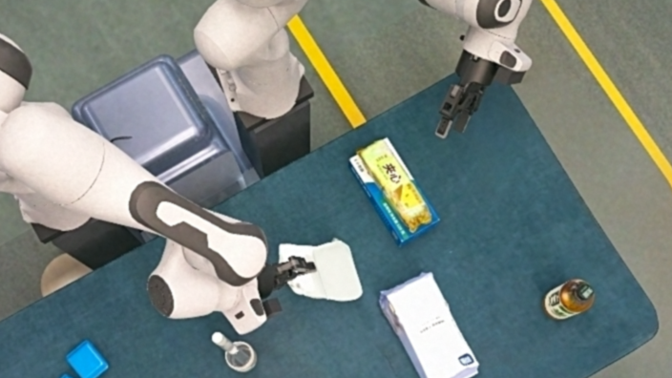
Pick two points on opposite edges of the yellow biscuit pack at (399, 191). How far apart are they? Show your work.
Actual span ≈ 19.6 cm
Edges: (369, 145), (420, 224)
Span in the image = sqrt((420 - 369)^2 + (224 - 145)^2) = 94 px
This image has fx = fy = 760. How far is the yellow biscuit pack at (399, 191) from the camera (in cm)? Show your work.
Depth = focal length * actual span / span in the image = 760 * 19.6 / 94 = 158.5 cm
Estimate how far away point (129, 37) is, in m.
2.496
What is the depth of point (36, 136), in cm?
92.8
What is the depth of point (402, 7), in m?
2.530
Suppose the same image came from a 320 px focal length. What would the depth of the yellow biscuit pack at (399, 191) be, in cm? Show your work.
Depth = focal length * actual span / span in the image = 320 * 19.6 / 94 = 66.7 cm
